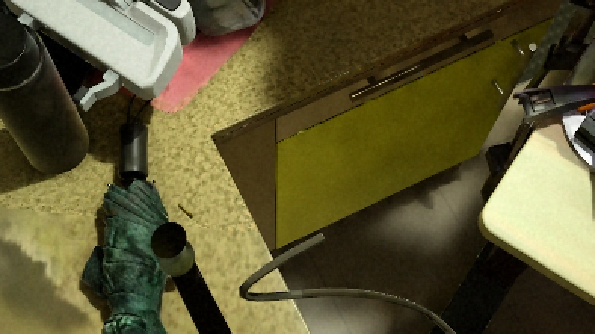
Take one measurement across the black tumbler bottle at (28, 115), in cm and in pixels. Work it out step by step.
Physical size ≈ 7.3 cm
Edges: (7, 130), (66, 89)
Apparent size = √((66 − 7)² + (130 − 89)²) = 72 px
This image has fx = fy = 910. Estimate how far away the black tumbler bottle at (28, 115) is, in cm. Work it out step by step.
Depth = focal length × physical size ÷ apparent size = 910 × 7.3 ÷ 72 = 92.3 cm
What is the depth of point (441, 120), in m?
1.47
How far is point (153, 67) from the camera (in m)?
0.89
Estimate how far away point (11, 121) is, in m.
0.89
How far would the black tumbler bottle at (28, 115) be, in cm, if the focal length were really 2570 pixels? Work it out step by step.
Depth = focal length × physical size ÷ apparent size = 2570 × 7.3 ÷ 72 = 260.6 cm
